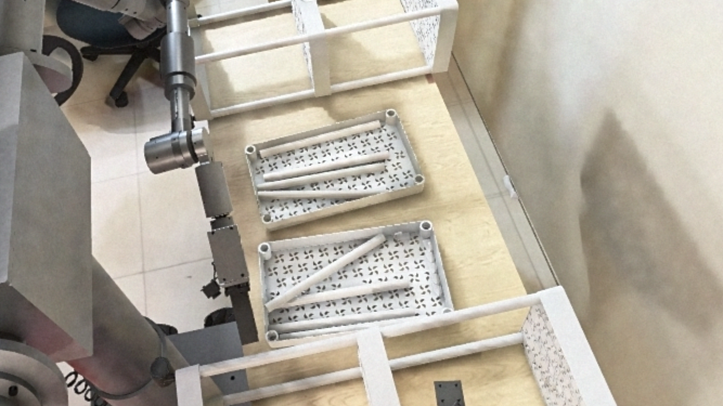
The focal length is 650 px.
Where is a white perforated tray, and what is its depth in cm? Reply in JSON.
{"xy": [426, 231], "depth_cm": 121.3}
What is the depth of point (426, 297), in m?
1.175
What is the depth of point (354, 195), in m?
1.297
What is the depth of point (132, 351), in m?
1.044
